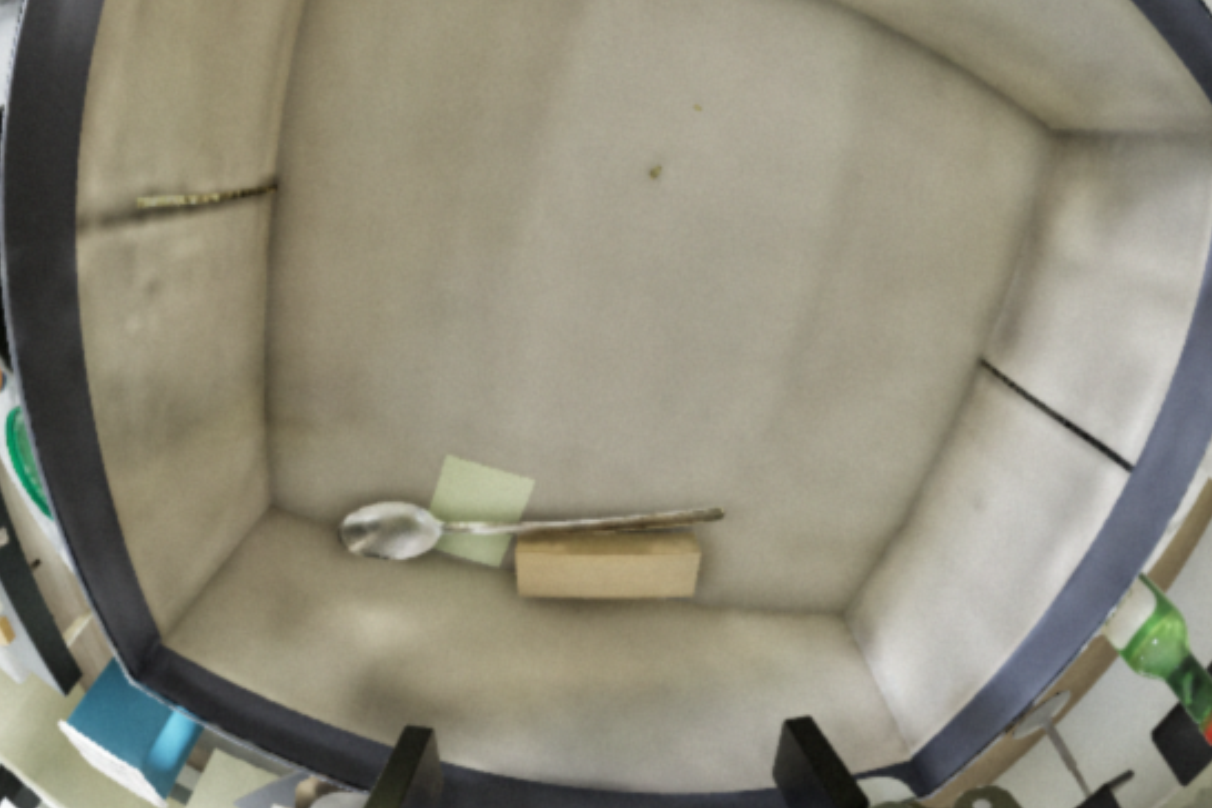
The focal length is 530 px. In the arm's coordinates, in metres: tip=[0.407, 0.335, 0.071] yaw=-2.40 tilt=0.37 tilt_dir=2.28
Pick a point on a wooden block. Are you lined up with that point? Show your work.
Wooden block: at (627, 573)
Going straight down, the gripper lands at: (602, 523)
Gap right in the picture ≈ 0.011 m
Gap up in the picture ≈ -0.019 m
Picture right, in the arm's axes = (cos(yaw), sin(yaw)) = (cos(-2.40), sin(-2.40)) = (-0.737, -0.675)
Picture up, in the arm's axes = (-sin(yaw), cos(yaw)) = (0.675, -0.737)
Move = gap right * picture right + gap up * picture up = 0.011 * (-0.737, -0.675) + (-0.019) * (0.675, -0.737) = (-0.021, 0.007) m
Goal = tip + move = (0.407, 0.335) + (-0.021, 0.007) = (0.386, 0.342) m
Length of the move = sqrt((-0.021)^2 + 0.007^2) = 0.022 m
Lined up (within 0.02 m)? 0.022 >= 0.02, so no
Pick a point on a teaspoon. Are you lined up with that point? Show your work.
Teaspoon: at (391, 542)
Going straight down, the gripper lands at: (602, 523)
Gap right in the picture ≈ -0.092 m
Gap up in the picture ≈ -0.015 m
Picture right, in the arm's axes = (cos(yaw), sin(yaw)) = (cos(-2.40), sin(-2.40)) = (-0.737, -0.675)
Picture up, in the arm's axes = (-sin(yaw), cos(yaw)) = (0.675, -0.737)
Move = gap right * picture right + gap up * picture up = -0.092 * (-0.737, -0.675) + (-0.015) * (0.675, -0.737) = (0.058, 0.073) m
Goal = tip + move = (0.407, 0.335) + (0.058, 0.073) = (0.465, 0.408) m
Length of the move = sqrt(0.058^2 + 0.073^2) = 0.093 m
Lined up (within 0.02 m)? 0.093 >= 0.02, so no
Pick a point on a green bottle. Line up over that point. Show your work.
Green bottle: at (1126, 624)
Going straight down, the gripper lands at: (602, 523)
Gap right in the picture ≈ 0.327 m
Gap up in the picture ≈ -0.073 m
Picture right, in the arm's axes = (cos(yaw), sin(yaw)) = (cos(-2.40), sin(-2.40)) = (-0.737, -0.675)
Picture up, in the arm's axes = (-sin(yaw), cos(yaw)) = (0.675, -0.737)
Move = gap right * picture right + gap up * picture up = 0.327 * (-0.737, -0.675) + (-0.073) * (0.675, -0.737) = (-0.290, -0.167) m
Goal = tip + move = (0.407, 0.335) + (-0.290, -0.167) = (0.117, 0.168) m
Length of the move = sqrt((-0.290)^2 + (-0.167)^2) = 0.335 m
Lined up before moving (within 0.02 m)? 0.335 >= 0.02, so no
